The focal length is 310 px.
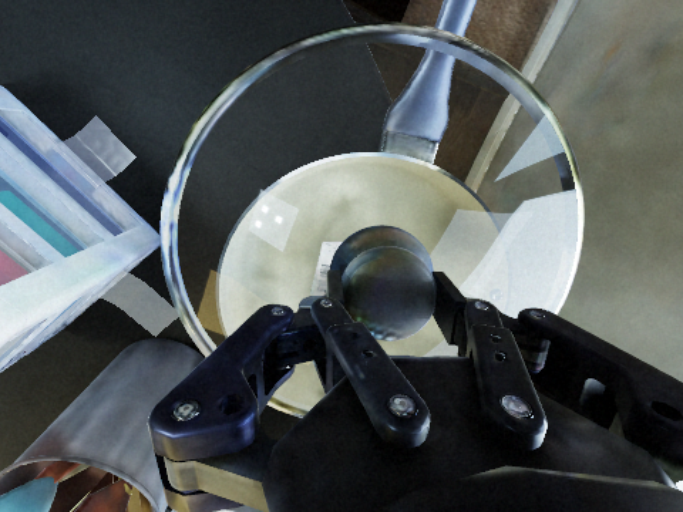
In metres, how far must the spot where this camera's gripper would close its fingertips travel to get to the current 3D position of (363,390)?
0.10

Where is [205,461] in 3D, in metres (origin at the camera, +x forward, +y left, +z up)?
(0.067, 0.030, -0.045)

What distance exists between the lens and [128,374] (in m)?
0.31

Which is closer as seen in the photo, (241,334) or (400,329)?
(241,334)

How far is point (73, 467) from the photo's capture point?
9.00 inches

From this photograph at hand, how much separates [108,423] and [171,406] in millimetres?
270

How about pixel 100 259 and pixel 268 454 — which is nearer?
pixel 268 454

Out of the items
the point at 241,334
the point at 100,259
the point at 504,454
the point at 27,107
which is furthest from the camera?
the point at 27,107

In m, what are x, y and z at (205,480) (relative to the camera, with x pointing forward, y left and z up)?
(0.068, 0.030, -0.050)

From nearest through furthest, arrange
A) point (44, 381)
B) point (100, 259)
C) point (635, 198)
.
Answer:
point (100, 259) < point (44, 381) < point (635, 198)

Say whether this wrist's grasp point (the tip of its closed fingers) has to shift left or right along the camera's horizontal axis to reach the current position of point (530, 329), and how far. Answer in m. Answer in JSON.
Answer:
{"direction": "right", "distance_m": 0.045}

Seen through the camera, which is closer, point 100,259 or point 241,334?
point 241,334

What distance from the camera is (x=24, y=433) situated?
41.1 centimetres

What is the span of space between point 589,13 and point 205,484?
1.16 m

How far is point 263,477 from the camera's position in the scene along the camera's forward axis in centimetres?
6.3

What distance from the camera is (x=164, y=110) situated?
0.29m

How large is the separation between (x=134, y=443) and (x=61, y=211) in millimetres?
207

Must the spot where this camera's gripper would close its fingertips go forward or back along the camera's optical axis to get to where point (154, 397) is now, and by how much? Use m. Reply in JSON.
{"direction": "forward", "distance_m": 0.128}

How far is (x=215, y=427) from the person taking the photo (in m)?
0.07

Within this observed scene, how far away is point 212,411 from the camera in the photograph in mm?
69

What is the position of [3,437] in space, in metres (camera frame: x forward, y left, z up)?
(0.412, 0.463, -0.248)

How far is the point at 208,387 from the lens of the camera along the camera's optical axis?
0.07 meters

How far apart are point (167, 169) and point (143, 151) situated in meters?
0.03

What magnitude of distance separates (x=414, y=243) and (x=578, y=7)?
1.10m

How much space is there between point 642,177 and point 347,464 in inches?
27.18

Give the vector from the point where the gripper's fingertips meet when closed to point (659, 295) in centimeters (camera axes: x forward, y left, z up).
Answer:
(26.9, -42.4, -3.9)

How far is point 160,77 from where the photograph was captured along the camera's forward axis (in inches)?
10.91
